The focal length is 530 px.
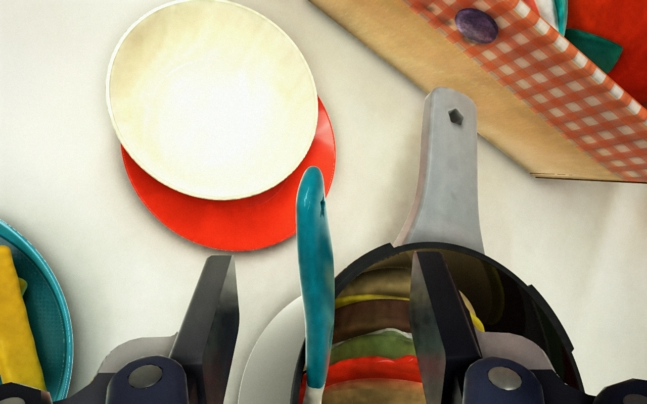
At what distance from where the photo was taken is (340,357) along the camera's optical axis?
19.2cm

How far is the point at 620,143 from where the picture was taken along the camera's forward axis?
24.0 centimetres

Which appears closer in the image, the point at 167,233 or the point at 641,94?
the point at 167,233

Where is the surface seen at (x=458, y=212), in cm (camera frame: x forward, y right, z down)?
(20.5, 5.2, 0.4)

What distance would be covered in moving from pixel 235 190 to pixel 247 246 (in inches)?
1.15

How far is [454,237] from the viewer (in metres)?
0.20

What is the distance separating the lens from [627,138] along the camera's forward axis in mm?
234

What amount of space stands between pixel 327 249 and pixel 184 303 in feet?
0.38

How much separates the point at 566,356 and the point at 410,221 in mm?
75

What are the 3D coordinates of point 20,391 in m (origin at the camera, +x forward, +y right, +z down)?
(0.081, -0.046, 0.029)

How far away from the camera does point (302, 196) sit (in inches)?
4.55

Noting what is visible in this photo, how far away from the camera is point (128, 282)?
220 millimetres

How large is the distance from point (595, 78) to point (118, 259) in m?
0.21

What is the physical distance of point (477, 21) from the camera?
216 millimetres

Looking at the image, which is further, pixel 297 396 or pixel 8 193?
pixel 8 193

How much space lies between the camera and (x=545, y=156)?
28.7cm

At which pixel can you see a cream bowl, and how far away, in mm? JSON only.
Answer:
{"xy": [168, 73], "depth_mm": 231}

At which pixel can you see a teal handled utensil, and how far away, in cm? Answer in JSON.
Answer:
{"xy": [317, 288], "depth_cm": 13.0}
